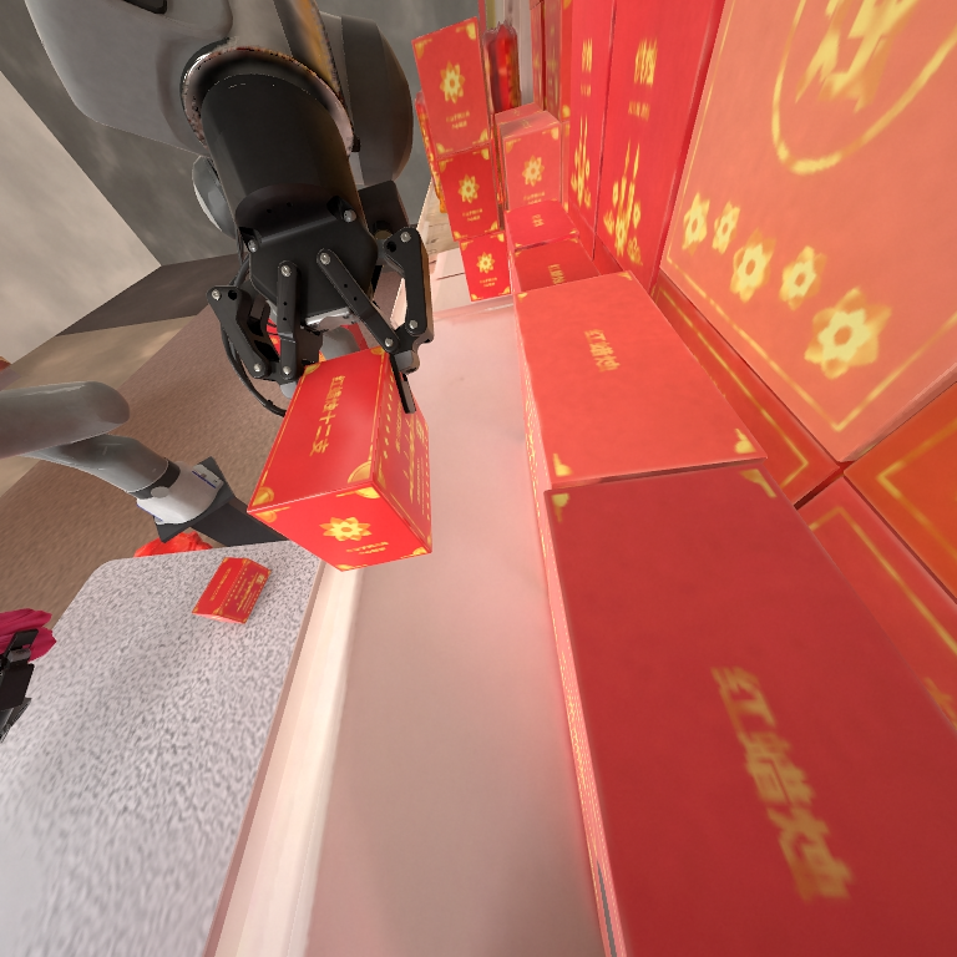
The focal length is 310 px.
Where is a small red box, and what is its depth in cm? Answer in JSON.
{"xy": [470, 201], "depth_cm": 37.8}
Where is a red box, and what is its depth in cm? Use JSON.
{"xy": [359, 441], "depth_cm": 15.3}
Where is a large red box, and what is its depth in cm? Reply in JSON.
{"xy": [637, 369], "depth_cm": 12.5}
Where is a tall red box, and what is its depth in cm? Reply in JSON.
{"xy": [664, 110], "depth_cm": 14.1}
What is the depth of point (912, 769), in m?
0.05
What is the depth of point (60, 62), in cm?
13.6
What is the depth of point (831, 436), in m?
0.09
